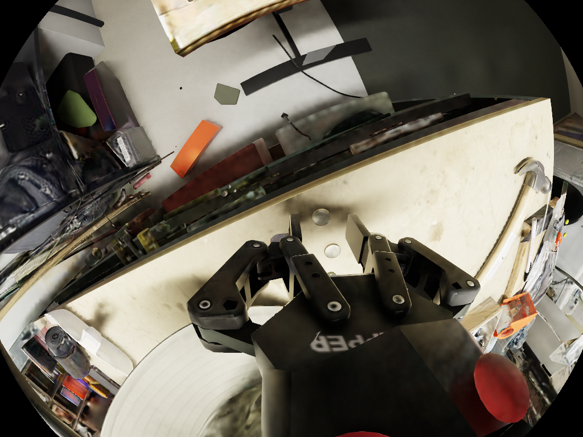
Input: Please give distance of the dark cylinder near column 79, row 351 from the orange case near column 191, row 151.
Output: 0.924 m
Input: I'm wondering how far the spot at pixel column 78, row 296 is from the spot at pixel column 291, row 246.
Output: 0.417 m
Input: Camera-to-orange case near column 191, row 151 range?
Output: 0.940 m
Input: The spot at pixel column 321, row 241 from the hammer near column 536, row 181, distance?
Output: 0.302 m
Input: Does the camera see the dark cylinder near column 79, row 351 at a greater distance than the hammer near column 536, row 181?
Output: yes
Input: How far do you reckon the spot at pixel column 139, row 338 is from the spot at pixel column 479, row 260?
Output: 0.537 m
